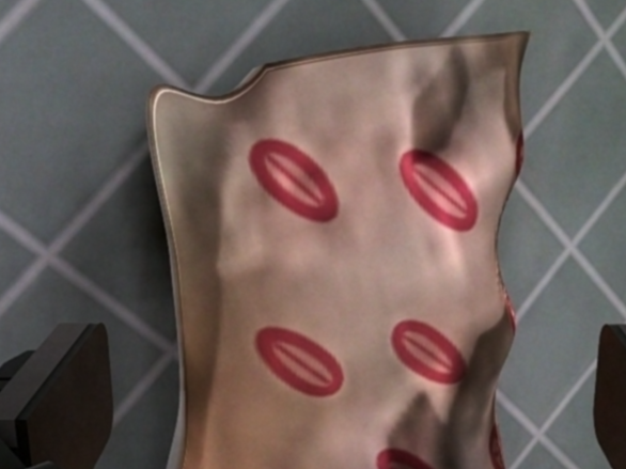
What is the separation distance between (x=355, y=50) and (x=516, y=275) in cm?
11.0

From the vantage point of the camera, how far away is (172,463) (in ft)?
0.638

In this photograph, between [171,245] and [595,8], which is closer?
[171,245]

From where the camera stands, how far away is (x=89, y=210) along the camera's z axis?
0.638ft

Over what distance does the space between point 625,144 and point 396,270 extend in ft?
0.366

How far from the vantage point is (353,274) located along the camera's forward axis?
0.181m

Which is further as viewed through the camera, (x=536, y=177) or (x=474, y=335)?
(x=536, y=177)

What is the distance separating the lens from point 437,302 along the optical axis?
190 mm

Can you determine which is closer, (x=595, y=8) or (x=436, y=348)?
(x=436, y=348)

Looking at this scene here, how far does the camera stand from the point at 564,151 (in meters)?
0.248

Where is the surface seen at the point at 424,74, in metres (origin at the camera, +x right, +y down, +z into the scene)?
(0.023, -0.033, 0.176)

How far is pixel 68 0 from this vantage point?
0.597 feet

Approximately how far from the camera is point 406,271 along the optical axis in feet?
0.607

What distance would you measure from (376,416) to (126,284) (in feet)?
0.214

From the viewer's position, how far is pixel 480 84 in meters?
0.182

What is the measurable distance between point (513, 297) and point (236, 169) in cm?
11.6

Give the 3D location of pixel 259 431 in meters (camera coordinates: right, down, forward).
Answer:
(-0.012, 0.042, 0.185)
